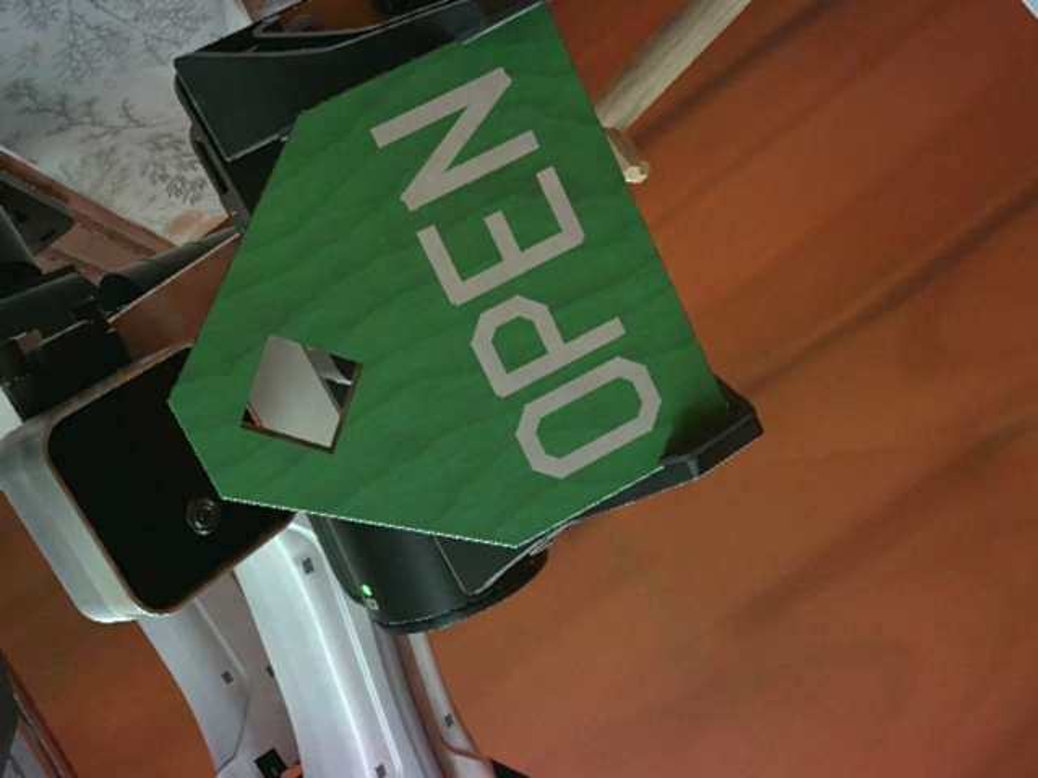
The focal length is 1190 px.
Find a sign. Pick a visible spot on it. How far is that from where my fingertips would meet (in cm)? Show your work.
Where the fingertips would meet: pixel (538, 660), depth ≈ 10.0 cm
Sign: pixel (467, 287), depth ≈ 17.7 cm
Ahead = object depth - fingertip depth = 17.7 - 10.0 = 7.7 cm
Right of the fingertips ≈ -0.9 cm
Down from the fingertips ≈ -3.8 cm
Distance = sqrt(ahead^2 + right^2 + down^2) = sqrt(7.7^2 + (-0.9)^2 + (-3.8)^2) = 8.6 cm
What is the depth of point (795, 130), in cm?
88.1
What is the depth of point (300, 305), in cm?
17.2
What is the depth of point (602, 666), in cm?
85.8
